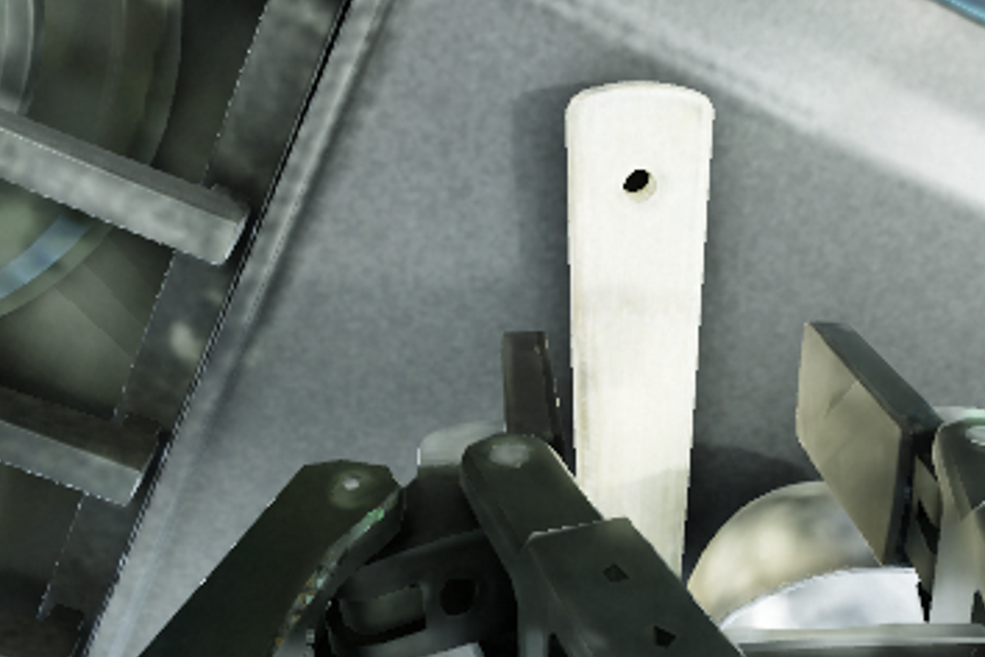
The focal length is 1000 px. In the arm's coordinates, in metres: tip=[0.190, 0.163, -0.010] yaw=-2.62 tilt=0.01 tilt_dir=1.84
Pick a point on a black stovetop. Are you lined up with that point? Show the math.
Black stovetop: pixel (293, 18)
Spot straight below the gripper: (638, 315)
Error right in the picture ≈ -0.067 m
Error up in the picture ≈ 0.056 m
Picture right, in the arm's axes = (cos(yaw), sin(yaw)) = (cos(-2.62), sin(-2.62)) = (-0.867, -0.498)
Picture up, in the arm's axes = (-sin(yaw), cos(yaw)) = (0.498, -0.867)
Move = error right * picture right + error up * picture up = -0.067 * (-0.867, -0.498) + 0.056 * (0.498, -0.867) = (0.086, -0.015) m
Goal = tip + move = (0.190, 0.163) + (0.086, -0.015) = (0.276, 0.148) m
Distance to move = sqrt(0.086^2 + (-0.015)^2) = 0.087 m
Lined up (within 0.02 m)? 0.087 >= 0.02, so no
